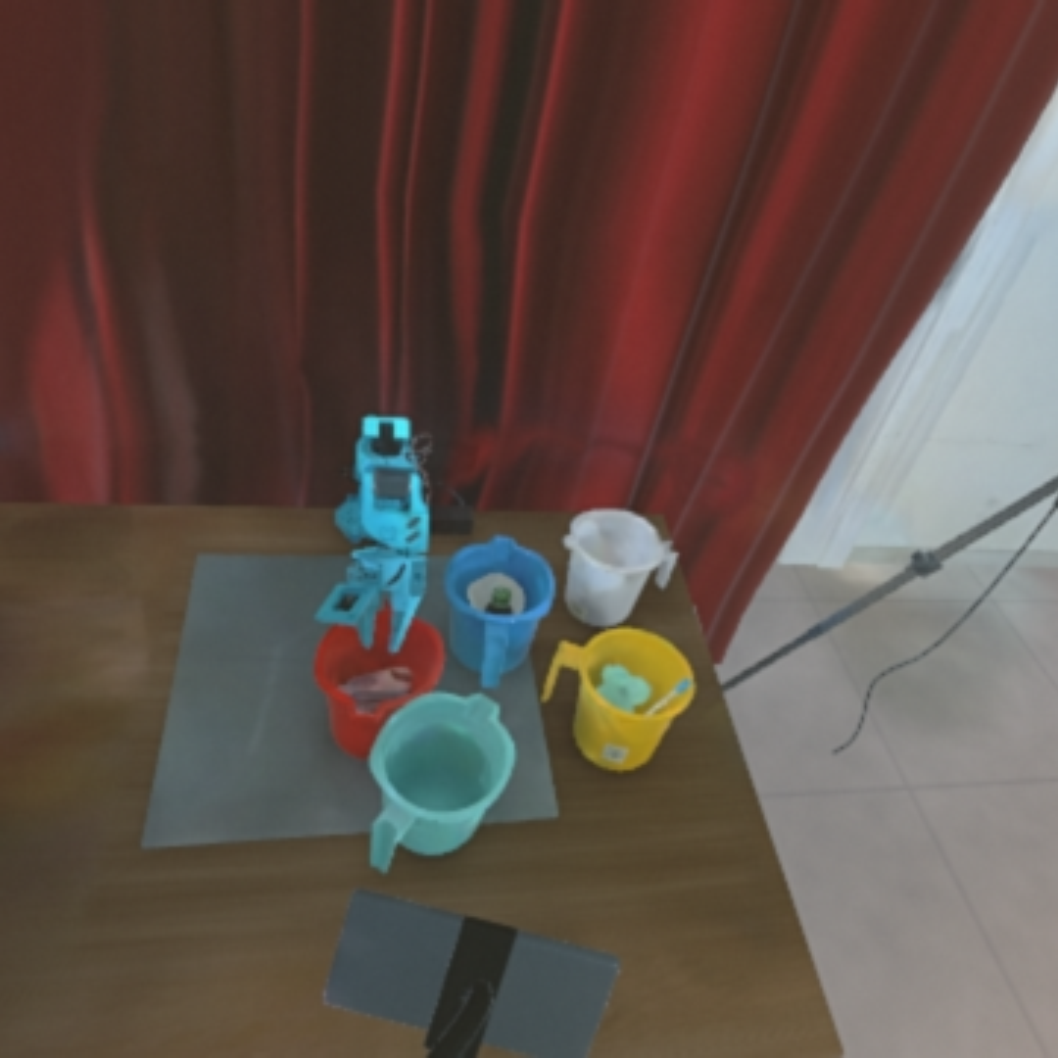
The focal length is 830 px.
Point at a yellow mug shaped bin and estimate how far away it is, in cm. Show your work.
Location: (598, 718)
Endpoints: (558, 650), (666, 727)
Size in the image = √((666 - 558)² + (727 - 650)²) = 133 px
True size ≈ 14.0 cm
Distance = focal length × true size / size in the image = 830 × 14.0 / 133 = 87.4 cm
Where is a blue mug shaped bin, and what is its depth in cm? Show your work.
Location: (515, 633)
Endpoints: (461, 661), (518, 546)
Size in the image = √((518 - 461)² + (661 - 546)²) = 128 px
True size ≈ 15.1 cm
Distance = focal length × true size / size in the image = 830 × 15.1 / 128 = 97.9 cm
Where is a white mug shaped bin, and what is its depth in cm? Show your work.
Location: (606, 598)
Endpoints: (567, 605), (649, 523)
Size in the image = √((649 - 567)² + (605 - 523)²) = 116 px
True size ≈ 15.1 cm
Distance = focal length × true size / size in the image = 830 × 15.1 / 116 = 108.0 cm
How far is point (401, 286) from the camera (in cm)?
124.5
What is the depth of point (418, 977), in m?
0.449
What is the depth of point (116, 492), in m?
1.403
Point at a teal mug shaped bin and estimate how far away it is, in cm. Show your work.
Location: (442, 747)
Endpoints: (442, 693), (442, 851)
Size in the image = 851 - 693 = 158 px
True size ≈ 14.8 cm
Distance = focal length × true size / size in the image = 830 × 14.8 / 158 = 77.7 cm
